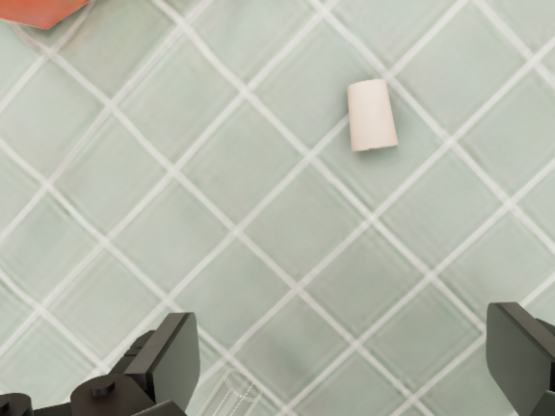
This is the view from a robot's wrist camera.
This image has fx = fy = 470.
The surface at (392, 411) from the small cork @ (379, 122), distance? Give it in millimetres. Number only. 138
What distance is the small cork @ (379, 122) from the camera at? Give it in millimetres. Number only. 186
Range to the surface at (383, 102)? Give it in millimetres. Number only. 187
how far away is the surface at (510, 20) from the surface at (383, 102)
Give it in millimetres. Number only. 65
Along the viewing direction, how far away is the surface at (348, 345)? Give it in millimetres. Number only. 221
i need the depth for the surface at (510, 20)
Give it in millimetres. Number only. 192
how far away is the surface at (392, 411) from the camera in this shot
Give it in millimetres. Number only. 224
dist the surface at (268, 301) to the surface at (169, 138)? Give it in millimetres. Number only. 87
